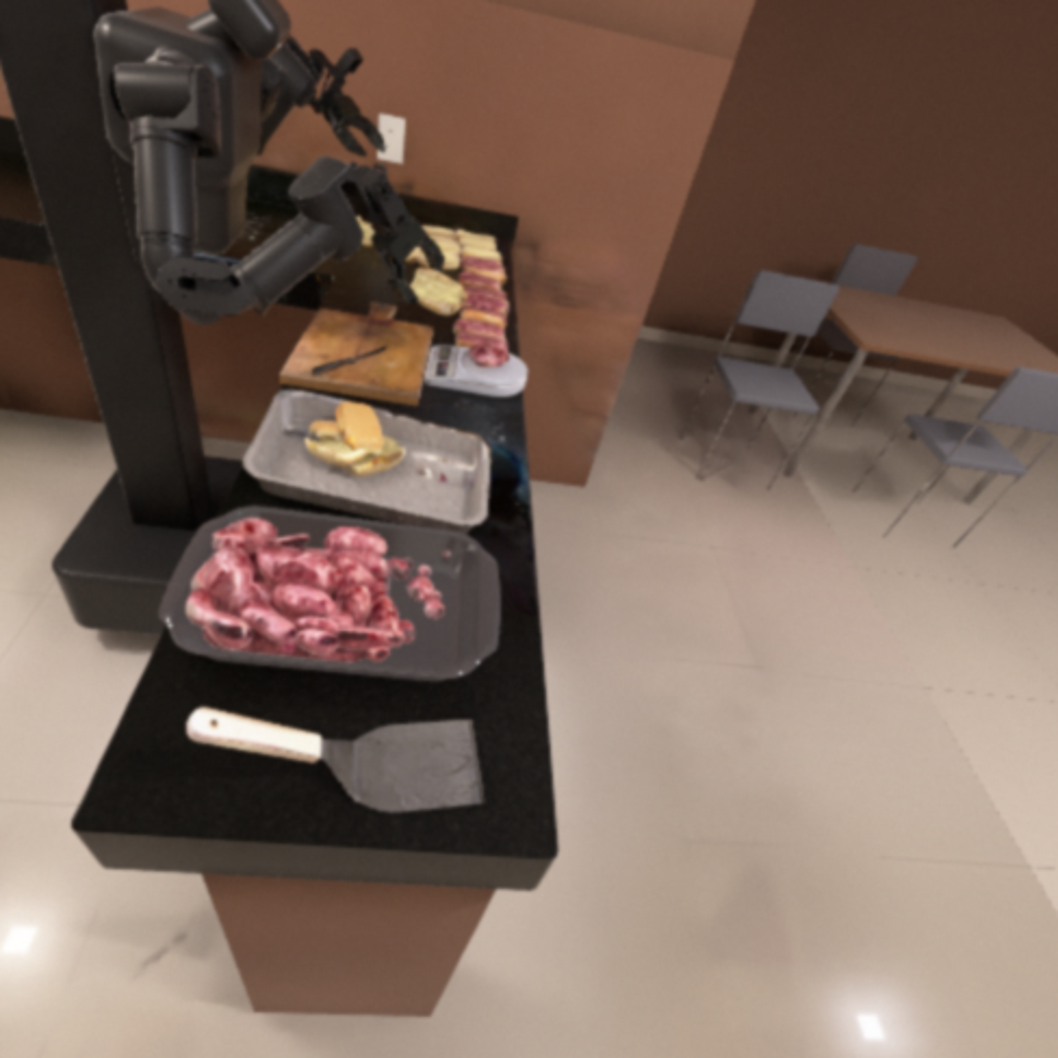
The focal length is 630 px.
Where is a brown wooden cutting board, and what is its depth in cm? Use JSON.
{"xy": [391, 382], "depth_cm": 131.6}
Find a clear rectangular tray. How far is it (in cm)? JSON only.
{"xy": [443, 644], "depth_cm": 87.6}
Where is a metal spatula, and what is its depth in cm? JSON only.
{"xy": [452, 775], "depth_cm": 74.6}
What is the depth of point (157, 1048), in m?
1.250
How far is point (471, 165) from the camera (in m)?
1.973
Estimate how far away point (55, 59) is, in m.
1.075
